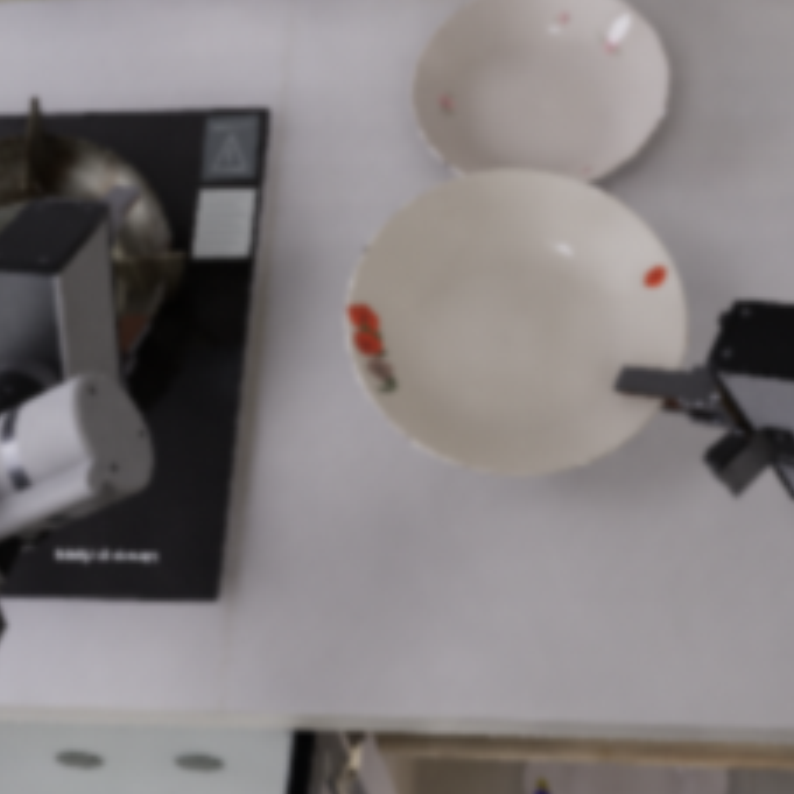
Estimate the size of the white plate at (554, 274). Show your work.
Actual span ≈ 20.3 cm
Edges: (347, 321), (689, 321)
Span in the image = 689 - 347 = 342 px
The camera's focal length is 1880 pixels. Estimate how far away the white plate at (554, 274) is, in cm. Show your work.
Distance = focal length × actual span / span in the image = 1880 × 20.3 / 342 = 111.6 cm
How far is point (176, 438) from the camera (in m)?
1.335
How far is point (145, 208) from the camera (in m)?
1.386
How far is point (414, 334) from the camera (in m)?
1.153
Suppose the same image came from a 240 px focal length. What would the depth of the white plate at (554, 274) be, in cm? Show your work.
Distance = focal length × actual span / span in the image = 240 × 20.3 / 342 = 14.2 cm
